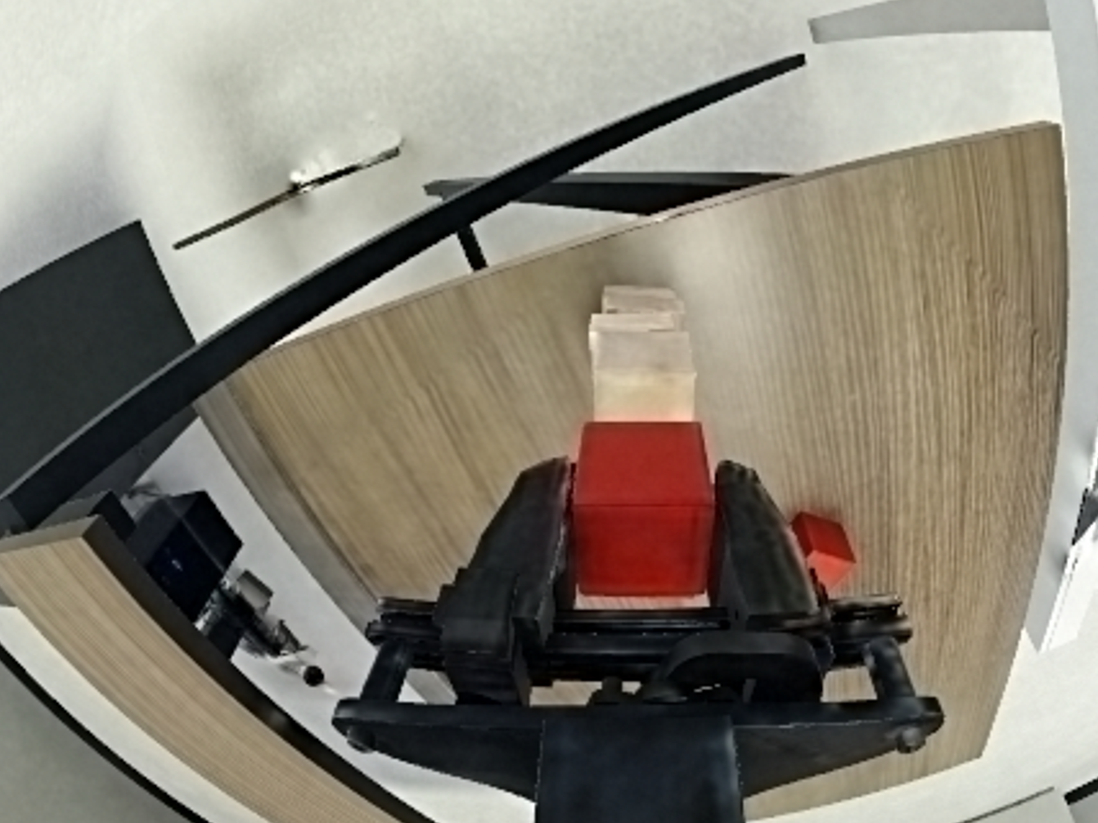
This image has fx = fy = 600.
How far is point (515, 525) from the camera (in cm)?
11.3
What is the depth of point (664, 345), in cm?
18.8
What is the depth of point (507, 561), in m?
0.104
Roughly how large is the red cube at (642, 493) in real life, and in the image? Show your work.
True span ≈ 4.1 cm
Edges: (642, 422), (642, 596)
Span in pixels = 596 - 422 = 174 px
